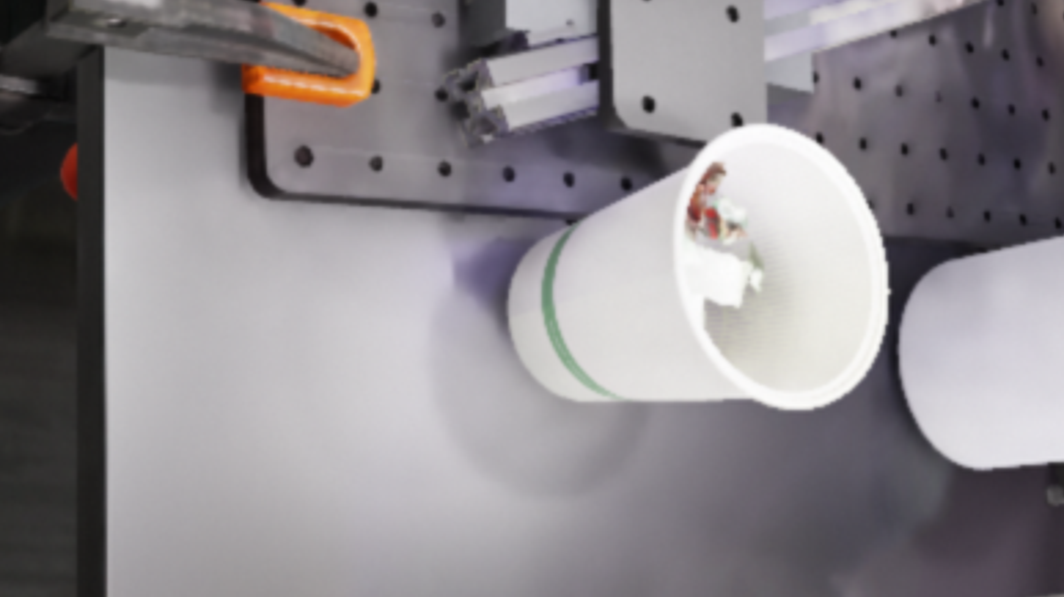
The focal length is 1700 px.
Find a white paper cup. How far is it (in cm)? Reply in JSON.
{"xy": [776, 348], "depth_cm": 57.5}
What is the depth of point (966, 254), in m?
0.757
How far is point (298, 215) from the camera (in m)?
0.538
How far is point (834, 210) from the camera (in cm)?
56.1
